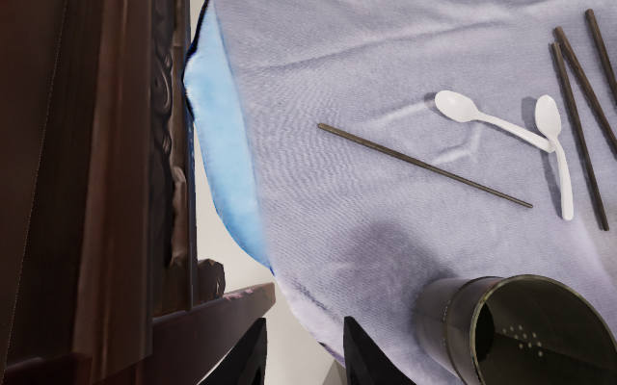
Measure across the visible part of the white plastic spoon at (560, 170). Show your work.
Actual size ≈ 14.6 cm
Endpoints: (542, 96), (572, 218)
Apparent size = √((572 − 542)² + (218 − 96)²) = 126 px
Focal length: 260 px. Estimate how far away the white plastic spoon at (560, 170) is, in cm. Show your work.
Distance from the camera = focal length × actual size / apparent size = 260 × 14.6 / 126 = 30.1 cm
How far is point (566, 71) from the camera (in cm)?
32.9
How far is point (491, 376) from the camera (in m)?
0.215
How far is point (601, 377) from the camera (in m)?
0.158
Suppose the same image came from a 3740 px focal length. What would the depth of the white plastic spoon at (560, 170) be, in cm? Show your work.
Distance from the camera = focal length × actual size / apparent size = 3740 × 14.6 / 126 = 433.4 cm
